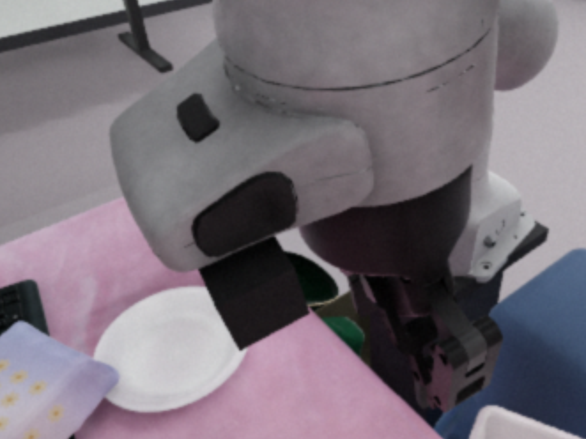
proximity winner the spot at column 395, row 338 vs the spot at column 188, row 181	The spot at column 188, row 181.
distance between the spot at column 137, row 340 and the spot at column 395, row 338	53.6 cm.
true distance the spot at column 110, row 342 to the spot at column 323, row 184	60.7 cm.
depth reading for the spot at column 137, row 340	72.7 cm.
